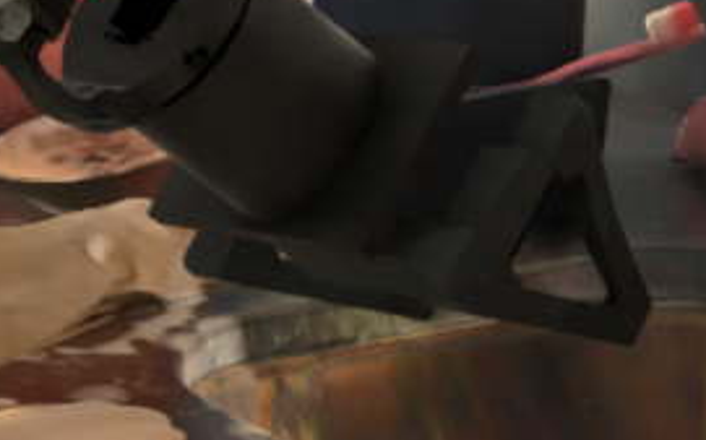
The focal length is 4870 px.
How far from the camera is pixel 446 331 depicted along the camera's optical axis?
1833 mm

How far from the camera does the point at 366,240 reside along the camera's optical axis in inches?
51.48

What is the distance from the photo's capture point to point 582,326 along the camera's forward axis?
1355 millimetres

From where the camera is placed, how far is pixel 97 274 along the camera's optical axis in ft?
5.831

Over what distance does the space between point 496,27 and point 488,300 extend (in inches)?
23.64

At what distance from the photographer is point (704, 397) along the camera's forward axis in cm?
187.5

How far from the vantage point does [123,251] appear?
1.795 m

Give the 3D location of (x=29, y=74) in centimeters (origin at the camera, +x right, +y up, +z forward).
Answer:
(-8.5, 3.8, 128.0)

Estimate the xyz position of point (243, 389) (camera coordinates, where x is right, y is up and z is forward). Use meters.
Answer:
(-0.040, -0.062, 1.779)

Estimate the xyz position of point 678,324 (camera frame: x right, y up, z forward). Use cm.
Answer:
(12.5, -4.0, 186.9)

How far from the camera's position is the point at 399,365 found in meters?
1.817

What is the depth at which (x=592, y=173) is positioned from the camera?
1.339 m

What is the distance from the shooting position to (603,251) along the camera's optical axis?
1.356 meters
